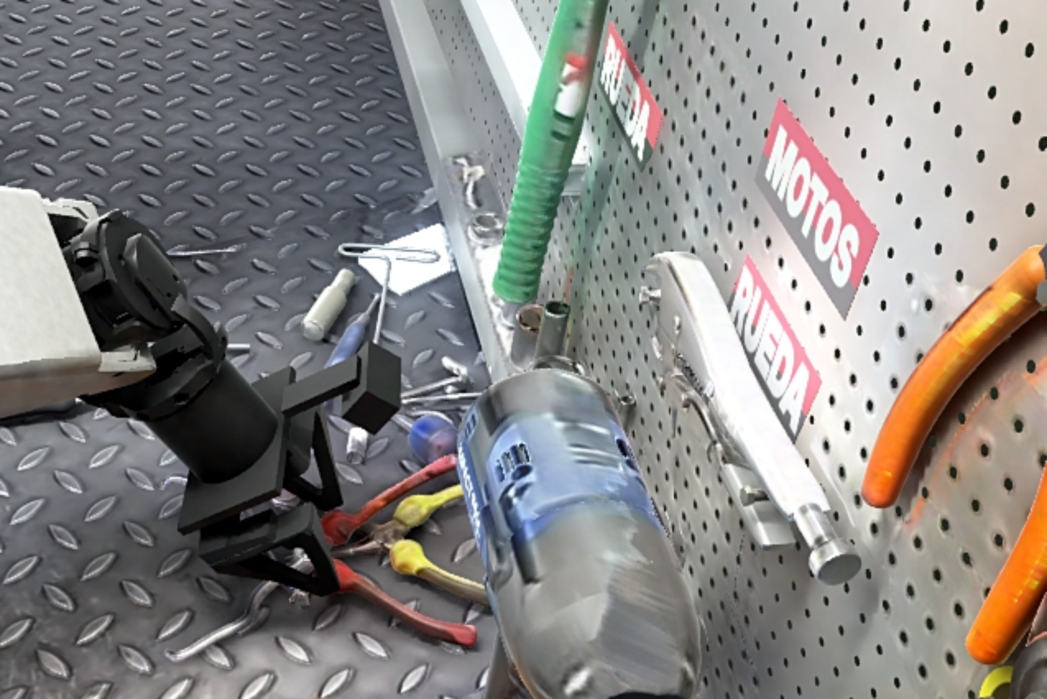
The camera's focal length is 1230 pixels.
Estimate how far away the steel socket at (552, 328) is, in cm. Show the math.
Actual size ≈ 3.7 cm
Edge pixels: (547, 355), (558, 301)
Size in the image = sqrt((558 - 547)^2 + (355 - 301)^2) = 55 px
Distance from the camera = focal length * actual size / size in the image = 1230 * 3.7 / 55 = 82.7 cm
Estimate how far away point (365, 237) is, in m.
1.044
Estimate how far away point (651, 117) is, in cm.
67.7
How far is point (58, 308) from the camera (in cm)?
55.5
